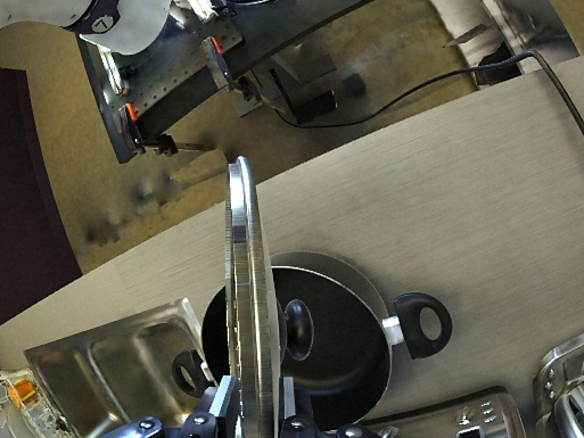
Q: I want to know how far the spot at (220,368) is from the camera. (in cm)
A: 43.0 cm
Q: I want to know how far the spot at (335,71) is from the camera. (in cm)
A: 129.7 cm
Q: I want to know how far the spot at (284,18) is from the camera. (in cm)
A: 47.7 cm
